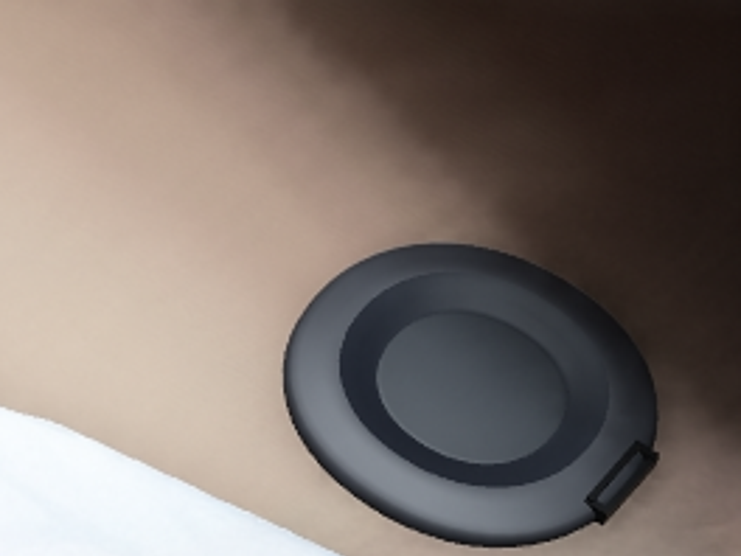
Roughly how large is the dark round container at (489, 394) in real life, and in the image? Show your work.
Physical span ~ 6.9 cm
Opposite edges: (303, 311), (642, 481)
Span in the image = sqrt((642 - 303)**2 + (481 - 311)**2) = 379 px
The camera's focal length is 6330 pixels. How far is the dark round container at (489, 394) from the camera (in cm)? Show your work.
Distance = focal length * physical span / span in the image = 6330 * 6.9 / 379 = 115.2 cm
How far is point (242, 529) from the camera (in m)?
1.109
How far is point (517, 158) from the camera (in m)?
1.175
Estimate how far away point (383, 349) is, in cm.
114.1
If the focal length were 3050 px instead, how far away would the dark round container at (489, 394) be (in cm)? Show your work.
Distance = focal length * physical span / span in the image = 3050 * 6.9 / 379 = 55.5 cm
